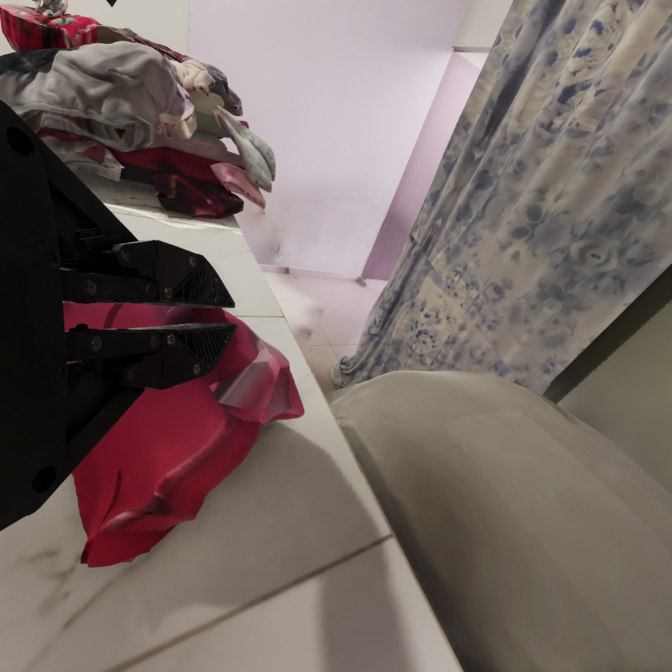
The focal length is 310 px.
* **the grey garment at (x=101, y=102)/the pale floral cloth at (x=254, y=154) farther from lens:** the pale floral cloth
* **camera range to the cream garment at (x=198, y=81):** 61.4cm
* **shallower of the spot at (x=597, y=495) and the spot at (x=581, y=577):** the spot at (x=581, y=577)
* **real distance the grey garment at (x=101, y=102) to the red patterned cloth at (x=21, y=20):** 13.4cm
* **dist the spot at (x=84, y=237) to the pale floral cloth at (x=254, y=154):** 81.0cm
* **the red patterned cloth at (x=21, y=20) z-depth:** 49.8cm
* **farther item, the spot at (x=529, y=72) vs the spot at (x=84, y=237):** the spot at (x=529, y=72)
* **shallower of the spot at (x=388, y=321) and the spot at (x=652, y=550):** the spot at (x=652, y=550)
